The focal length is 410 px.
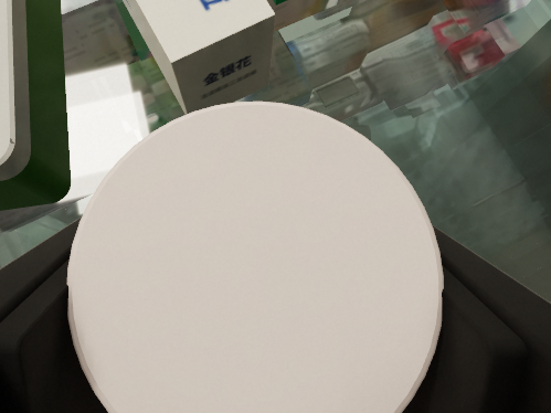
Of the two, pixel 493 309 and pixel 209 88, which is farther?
pixel 209 88

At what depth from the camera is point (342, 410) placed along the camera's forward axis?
0.04m

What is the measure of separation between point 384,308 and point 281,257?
12 mm

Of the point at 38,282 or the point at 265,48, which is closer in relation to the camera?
the point at 38,282

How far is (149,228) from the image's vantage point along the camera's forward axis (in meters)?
0.04

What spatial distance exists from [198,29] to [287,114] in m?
0.10

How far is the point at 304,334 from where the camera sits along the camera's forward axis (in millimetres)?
42

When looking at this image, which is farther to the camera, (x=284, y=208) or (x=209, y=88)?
(x=209, y=88)

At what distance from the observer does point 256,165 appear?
46 millimetres

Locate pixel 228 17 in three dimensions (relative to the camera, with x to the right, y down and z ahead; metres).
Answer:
(-0.015, -0.061, 0.133)

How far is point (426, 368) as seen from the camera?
4.3cm

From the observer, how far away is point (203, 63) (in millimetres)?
137

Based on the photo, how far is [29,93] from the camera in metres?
0.14

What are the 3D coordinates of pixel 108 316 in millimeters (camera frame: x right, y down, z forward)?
(-17, 11, 41)

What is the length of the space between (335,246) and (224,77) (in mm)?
122

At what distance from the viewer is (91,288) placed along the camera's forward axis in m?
0.04

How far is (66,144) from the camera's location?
161 millimetres

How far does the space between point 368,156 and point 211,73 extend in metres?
0.11

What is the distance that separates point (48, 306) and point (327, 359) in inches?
1.09

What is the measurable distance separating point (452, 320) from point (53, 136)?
15.1 cm

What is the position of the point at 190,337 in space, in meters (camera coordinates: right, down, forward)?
(-0.009, 0.013, 0.041)
